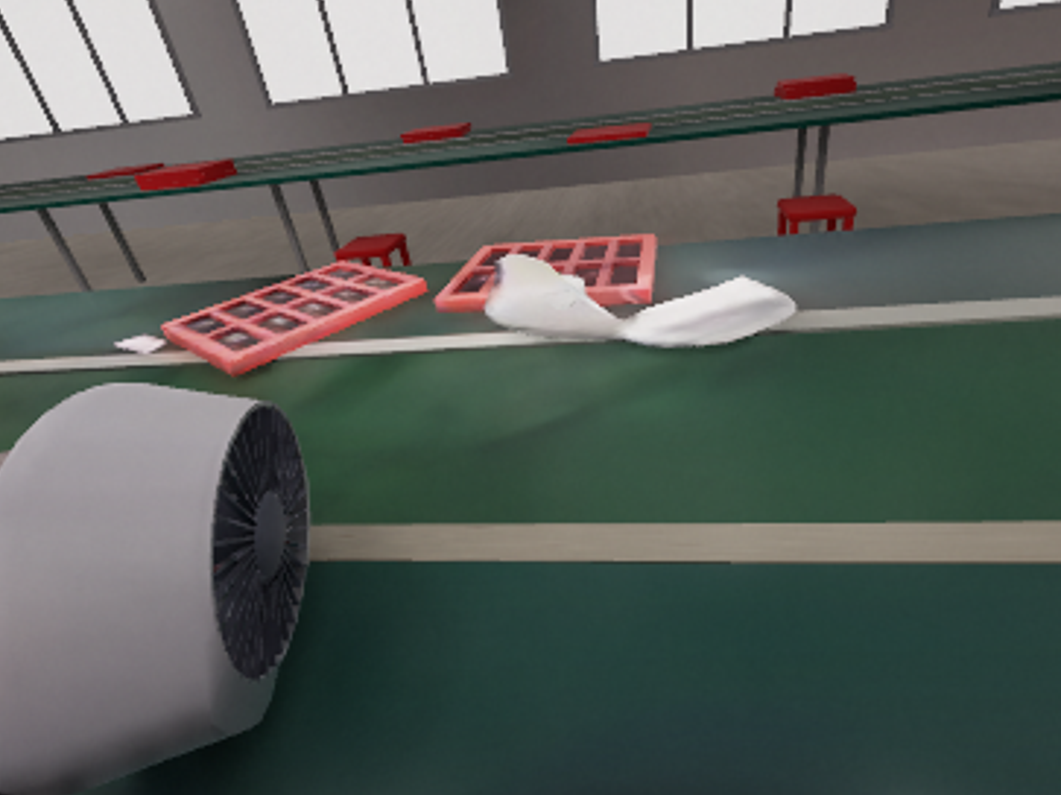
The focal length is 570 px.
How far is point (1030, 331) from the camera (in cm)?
76.5
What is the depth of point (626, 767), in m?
0.356
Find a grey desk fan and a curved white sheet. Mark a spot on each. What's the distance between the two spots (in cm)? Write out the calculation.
Grey desk fan: at (121, 548), depth ≈ 30.6 cm
Curved white sheet: at (735, 311), depth ≈ 88.2 cm
Gap across the image ≈ 53.2 cm
Depth gap = 88.2 − 30.6 = 57.6 cm
Distance = √(gap across the image² + depth gap²) = √(53.2² + 57.6²) = 78.4 cm
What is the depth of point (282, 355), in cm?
96.5
